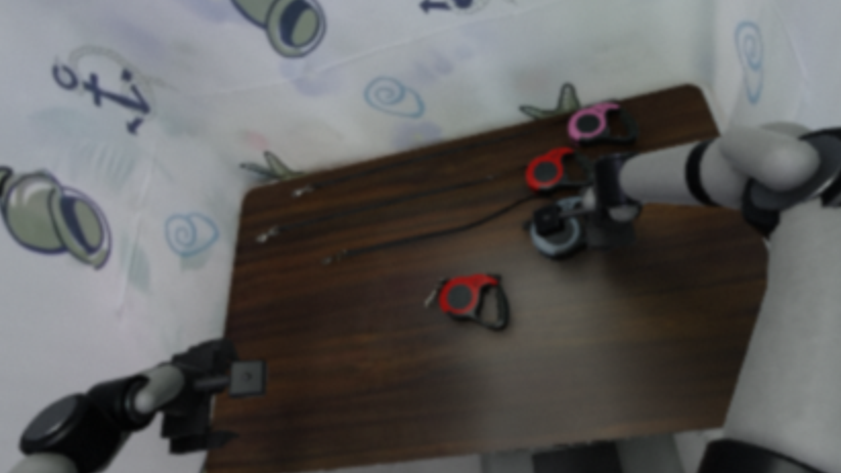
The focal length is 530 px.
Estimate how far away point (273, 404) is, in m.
0.954
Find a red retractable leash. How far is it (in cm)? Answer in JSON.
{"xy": [541, 168], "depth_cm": 98.2}
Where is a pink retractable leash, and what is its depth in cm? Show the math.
Position in the image: (588, 123)
Opposite edges: (568, 124), (637, 124)
Size in pixels = 637 - 568 = 69 px
Physical size ~ 12.4 cm
Distance = focal length * physical size / size in pixels = 530 * 12.4 / 69 = 95.2 cm
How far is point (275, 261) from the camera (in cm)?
110.1
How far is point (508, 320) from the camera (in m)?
0.883
